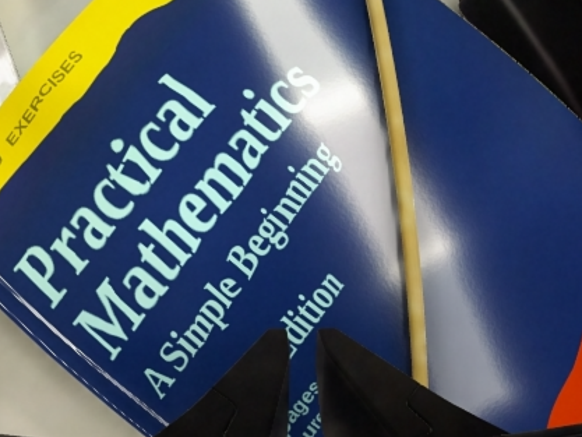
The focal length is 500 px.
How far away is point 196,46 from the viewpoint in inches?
6.20

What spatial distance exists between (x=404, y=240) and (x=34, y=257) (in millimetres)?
116

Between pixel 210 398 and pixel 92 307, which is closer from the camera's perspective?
pixel 210 398

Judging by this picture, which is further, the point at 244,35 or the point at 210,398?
the point at 244,35

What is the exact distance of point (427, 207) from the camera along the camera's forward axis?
0.504 feet

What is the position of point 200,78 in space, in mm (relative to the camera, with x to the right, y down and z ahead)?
(-29, -46, 156)

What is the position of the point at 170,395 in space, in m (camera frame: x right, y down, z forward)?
(-0.036, 0.053, 0.140)

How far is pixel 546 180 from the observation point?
157 millimetres

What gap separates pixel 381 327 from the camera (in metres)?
0.147

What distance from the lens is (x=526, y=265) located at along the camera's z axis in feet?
0.502

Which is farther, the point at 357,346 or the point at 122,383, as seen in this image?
the point at 122,383

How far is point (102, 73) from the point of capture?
155 millimetres

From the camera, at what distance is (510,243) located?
154 millimetres

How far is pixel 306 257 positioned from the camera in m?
0.149

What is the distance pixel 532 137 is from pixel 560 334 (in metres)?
0.069

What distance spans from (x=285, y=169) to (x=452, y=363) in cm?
8.1

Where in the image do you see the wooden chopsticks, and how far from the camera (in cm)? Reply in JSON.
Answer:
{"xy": [392, 115], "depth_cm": 15.1}
